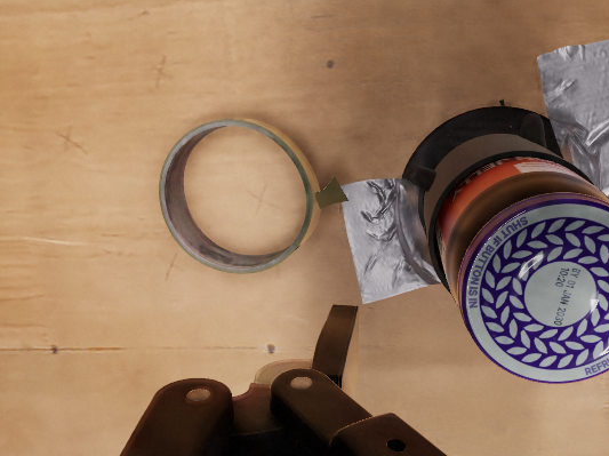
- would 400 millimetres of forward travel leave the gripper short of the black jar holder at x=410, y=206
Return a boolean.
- False
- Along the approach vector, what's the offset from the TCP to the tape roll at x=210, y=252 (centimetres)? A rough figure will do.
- 15 centimetres
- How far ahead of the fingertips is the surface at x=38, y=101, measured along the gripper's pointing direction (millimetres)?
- 163 millimetres
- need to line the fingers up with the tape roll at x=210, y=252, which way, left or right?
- Left
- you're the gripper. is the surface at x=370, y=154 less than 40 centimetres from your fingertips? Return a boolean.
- True
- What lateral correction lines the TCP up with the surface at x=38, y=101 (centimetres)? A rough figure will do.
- 23 centimetres to the left
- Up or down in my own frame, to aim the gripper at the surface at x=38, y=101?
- Up
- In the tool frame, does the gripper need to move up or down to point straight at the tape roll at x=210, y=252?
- Down
